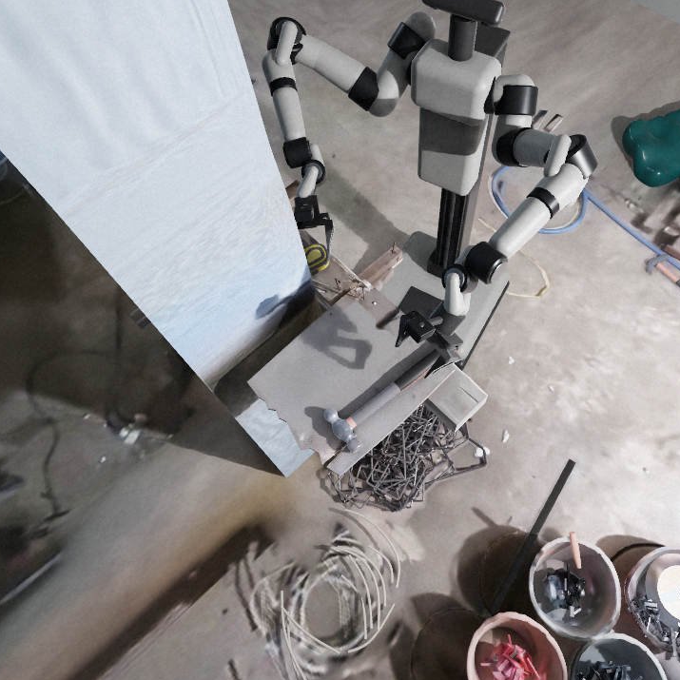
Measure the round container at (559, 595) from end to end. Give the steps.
Physical size: about 29.2 cm
Opposite edges: (541, 618), (610, 560)
Size in the image = sqrt((610 - 541)^2 + (618 - 560)^2) = 90 px
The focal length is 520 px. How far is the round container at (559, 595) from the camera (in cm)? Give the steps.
Distance = focal length * physical size / size in the image = 520 * 29.2 / 90 = 168.7 cm
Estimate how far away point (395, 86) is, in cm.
129.1
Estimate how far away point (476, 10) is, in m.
1.066
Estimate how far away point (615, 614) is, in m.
1.608
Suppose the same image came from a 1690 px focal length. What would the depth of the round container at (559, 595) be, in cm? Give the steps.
Distance = focal length * physical size / size in the image = 1690 * 29.2 / 90 = 548.3 cm
